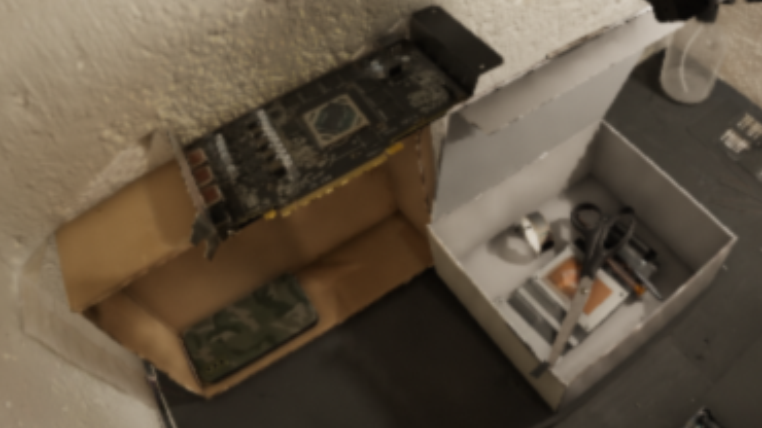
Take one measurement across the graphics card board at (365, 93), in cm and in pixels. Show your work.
Physical size: about 25.6 cm
Edges: (189, 195), (472, 32)
Size in pixels = sqrt((472 - 189)^2 + (195 - 32)^2) = 327 px
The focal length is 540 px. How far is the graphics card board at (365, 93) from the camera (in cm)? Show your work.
Depth = focal length * physical size / size in pixels = 540 * 25.6 / 327 = 42.3 cm
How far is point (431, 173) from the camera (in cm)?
47.9
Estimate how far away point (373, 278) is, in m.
0.581
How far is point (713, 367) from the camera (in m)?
0.483
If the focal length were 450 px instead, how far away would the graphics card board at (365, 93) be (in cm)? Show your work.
Depth = focal length * physical size / size in pixels = 450 * 25.6 / 327 = 35.2 cm
